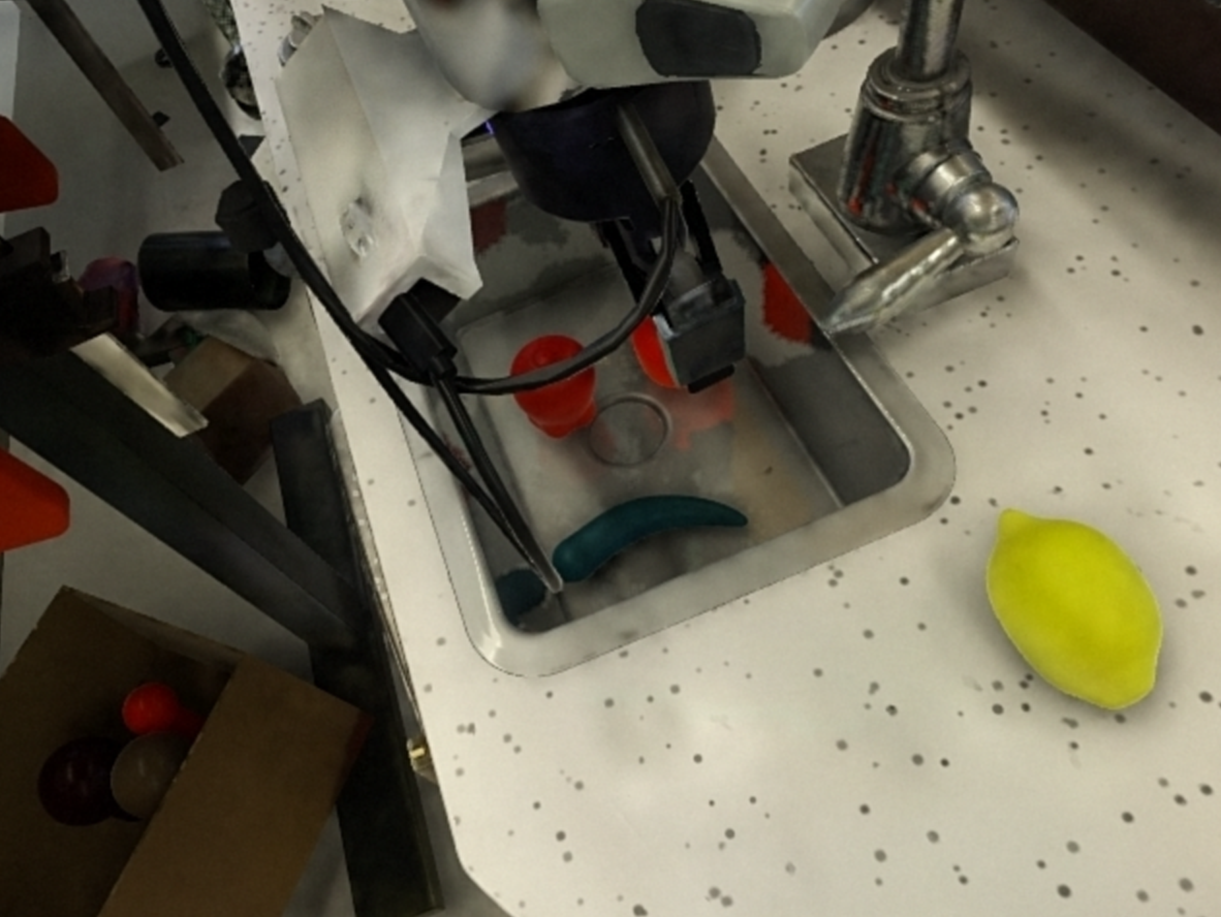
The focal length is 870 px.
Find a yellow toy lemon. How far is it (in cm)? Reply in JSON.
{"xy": [1066, 592], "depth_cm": 24.7}
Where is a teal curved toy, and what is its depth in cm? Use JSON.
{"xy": [580, 565], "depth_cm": 37.5}
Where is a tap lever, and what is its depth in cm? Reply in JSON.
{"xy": [948, 206], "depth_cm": 30.8}
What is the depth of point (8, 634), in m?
1.048
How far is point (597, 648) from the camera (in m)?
0.301
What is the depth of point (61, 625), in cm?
86.0
